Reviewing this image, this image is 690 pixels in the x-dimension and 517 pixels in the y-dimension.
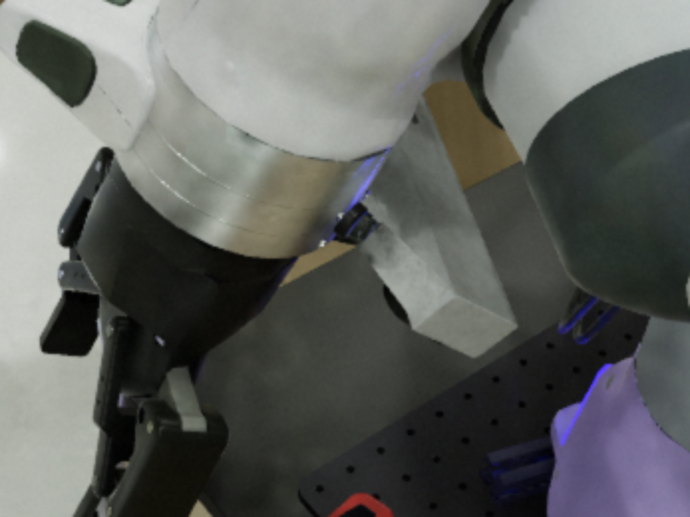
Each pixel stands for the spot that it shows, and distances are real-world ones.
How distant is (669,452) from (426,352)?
0.283 meters

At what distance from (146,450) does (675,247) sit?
19.7 centimetres

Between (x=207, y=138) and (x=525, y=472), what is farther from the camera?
(x=525, y=472)

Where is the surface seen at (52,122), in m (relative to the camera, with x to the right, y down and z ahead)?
(-0.173, -0.081, 0.867)

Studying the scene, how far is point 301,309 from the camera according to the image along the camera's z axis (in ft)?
3.401

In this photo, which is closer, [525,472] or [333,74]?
[333,74]

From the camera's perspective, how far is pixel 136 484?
508 millimetres

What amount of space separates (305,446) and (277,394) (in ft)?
0.146

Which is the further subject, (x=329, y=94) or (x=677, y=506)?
(x=677, y=506)

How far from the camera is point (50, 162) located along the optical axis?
33.29 inches

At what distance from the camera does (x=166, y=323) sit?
1.651 ft

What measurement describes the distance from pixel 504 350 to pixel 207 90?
62.5 centimetres

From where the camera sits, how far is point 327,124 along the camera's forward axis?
0.436 meters

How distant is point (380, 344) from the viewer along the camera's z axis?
102.3 centimetres

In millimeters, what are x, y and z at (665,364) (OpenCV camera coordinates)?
(157, 53, 741)

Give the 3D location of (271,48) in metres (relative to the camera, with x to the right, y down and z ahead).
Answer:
(-0.021, -0.060, 0.421)

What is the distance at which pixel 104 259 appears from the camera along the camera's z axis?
50.1 cm

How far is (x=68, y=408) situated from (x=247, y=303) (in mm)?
259

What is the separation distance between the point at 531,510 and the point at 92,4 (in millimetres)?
559

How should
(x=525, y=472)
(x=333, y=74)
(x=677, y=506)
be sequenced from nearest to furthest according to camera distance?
(x=333, y=74), (x=677, y=506), (x=525, y=472)

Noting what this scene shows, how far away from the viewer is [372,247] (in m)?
0.511

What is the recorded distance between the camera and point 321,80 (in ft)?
1.396

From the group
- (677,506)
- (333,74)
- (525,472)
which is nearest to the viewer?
(333,74)
